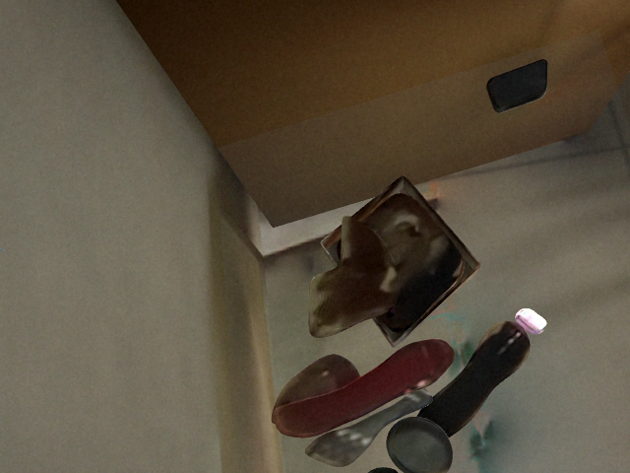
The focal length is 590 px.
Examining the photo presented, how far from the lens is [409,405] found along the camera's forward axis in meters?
0.366

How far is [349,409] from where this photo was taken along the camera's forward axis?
36.9cm

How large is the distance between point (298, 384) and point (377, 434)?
0.058m

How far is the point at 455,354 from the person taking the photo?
373mm

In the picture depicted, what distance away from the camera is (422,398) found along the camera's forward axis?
0.367 m

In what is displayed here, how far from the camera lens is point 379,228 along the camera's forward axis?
381 mm

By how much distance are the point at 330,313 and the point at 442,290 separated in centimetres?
7.2

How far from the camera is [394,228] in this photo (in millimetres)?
378

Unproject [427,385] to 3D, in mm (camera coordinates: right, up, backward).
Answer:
(70, -93, -368)

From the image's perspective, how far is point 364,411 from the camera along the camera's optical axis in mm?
368

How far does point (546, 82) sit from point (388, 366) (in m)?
0.227

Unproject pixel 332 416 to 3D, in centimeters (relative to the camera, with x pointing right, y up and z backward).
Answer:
(1.1, -11.2, -36.9)

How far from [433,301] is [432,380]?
1.95 inches

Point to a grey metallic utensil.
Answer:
(332,442)

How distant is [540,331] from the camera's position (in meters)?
0.371
